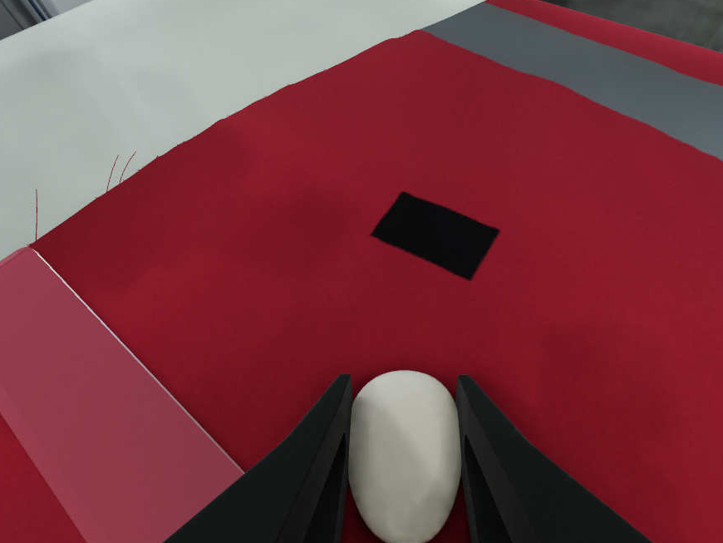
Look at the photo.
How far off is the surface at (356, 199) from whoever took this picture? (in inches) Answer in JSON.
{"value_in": 6.0}
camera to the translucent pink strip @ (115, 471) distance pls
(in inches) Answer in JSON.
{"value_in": 4.3}
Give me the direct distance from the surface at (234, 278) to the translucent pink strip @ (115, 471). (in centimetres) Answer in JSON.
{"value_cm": 6.3}
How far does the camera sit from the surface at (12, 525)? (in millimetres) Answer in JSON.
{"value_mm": 109}
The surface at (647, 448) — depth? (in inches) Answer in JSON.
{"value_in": 4.0}
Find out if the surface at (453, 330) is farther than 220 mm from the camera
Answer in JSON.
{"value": false}
